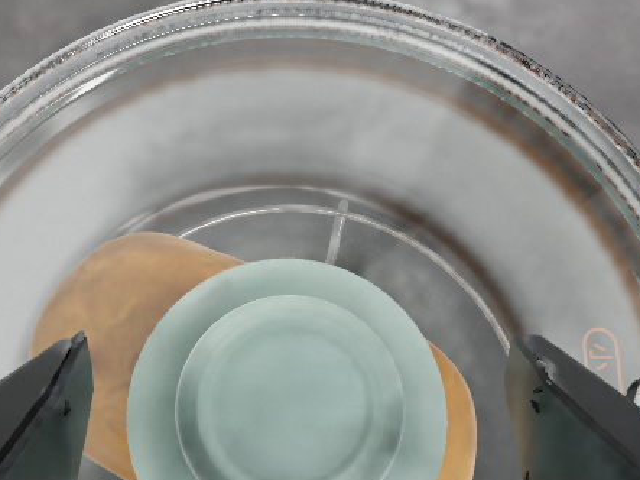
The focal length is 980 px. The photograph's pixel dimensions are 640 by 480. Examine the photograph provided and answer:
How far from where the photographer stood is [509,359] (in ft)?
0.432

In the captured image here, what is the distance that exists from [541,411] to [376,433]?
21 millimetres

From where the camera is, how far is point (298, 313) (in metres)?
0.128

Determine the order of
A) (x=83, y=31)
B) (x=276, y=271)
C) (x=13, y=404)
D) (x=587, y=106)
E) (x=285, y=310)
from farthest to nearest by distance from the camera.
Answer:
(x=83, y=31) > (x=587, y=106) > (x=276, y=271) > (x=285, y=310) > (x=13, y=404)

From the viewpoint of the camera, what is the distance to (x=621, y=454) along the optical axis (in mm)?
97

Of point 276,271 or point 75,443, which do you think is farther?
point 276,271

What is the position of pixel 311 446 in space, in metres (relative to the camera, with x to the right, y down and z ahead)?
(-0.001, 0.026, 0.124)

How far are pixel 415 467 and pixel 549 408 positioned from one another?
1.59 inches

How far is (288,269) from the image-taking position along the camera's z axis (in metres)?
0.155

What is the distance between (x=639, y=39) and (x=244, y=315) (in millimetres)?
258

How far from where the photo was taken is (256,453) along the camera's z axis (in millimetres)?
124

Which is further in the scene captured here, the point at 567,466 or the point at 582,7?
the point at 582,7

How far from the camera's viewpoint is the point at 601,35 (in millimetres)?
343

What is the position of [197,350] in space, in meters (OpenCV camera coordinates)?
(-0.016, 0.015, 0.128)

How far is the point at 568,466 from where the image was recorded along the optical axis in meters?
0.108

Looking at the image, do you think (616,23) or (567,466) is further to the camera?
(616,23)

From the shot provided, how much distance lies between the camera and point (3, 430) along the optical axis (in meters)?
0.101

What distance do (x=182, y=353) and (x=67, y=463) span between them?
0.120 feet

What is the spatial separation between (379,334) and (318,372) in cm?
2.7

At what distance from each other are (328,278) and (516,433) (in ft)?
0.134

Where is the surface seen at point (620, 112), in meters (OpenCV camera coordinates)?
(0.101, -0.043, 0.337)

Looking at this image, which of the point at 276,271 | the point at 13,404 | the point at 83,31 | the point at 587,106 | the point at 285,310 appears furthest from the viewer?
the point at 83,31

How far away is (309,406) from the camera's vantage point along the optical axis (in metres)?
0.125
